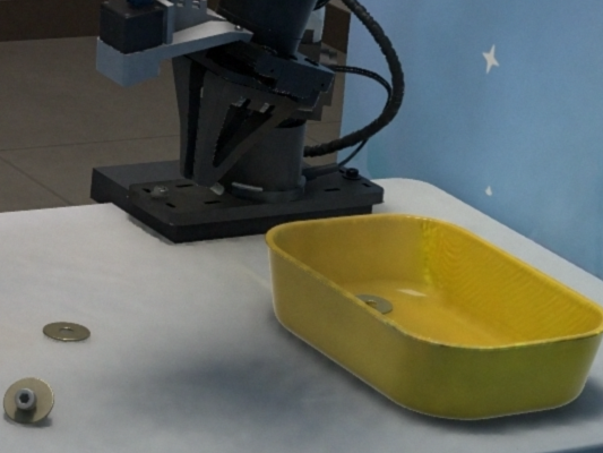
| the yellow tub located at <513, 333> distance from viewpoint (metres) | 1.95 |
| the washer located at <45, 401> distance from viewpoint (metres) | 1.73 |
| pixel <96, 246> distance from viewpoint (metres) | 2.06 |
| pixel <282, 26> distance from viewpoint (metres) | 1.73 |
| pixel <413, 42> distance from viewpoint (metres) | 2.30 |
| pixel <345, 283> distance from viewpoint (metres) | 2.00 |
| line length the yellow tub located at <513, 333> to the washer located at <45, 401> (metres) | 0.38 |
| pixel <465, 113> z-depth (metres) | 2.25 |
